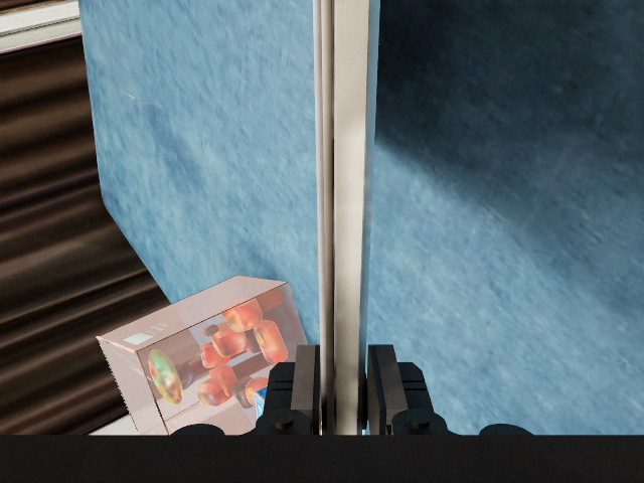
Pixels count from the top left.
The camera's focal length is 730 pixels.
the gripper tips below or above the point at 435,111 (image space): below
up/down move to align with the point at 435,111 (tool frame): up: 5.7 centimeters
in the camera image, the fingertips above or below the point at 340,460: above
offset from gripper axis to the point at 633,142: right: 9.1 centimeters / up: 5.8 centimeters
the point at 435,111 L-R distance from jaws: right: 4.1 centimeters
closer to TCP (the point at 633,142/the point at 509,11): the point at 633,142
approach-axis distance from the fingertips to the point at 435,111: 12.6 centimeters
